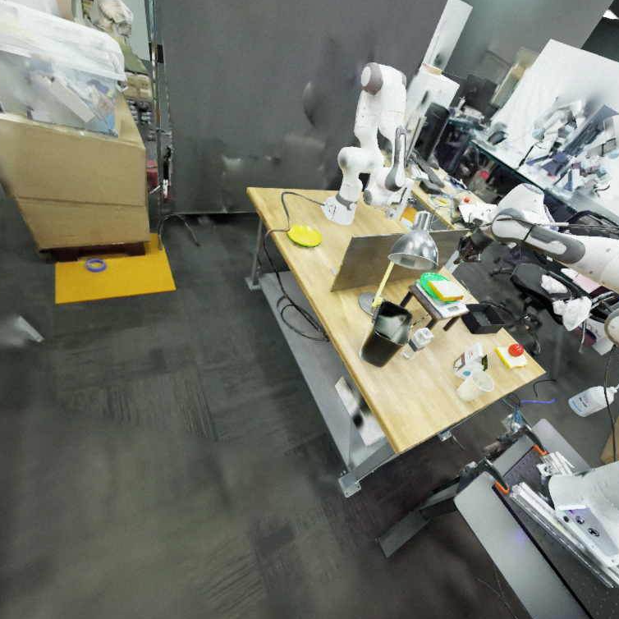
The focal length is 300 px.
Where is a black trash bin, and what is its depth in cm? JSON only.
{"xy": [382, 326], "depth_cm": 120.2}
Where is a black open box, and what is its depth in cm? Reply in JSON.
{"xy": [491, 319], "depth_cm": 149.6}
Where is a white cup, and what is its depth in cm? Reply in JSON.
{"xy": [480, 386], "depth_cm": 112.5}
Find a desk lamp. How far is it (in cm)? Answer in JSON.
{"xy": [409, 245], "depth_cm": 87.9}
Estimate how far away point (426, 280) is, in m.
1.268
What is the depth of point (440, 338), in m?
1.324
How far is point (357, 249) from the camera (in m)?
1.173
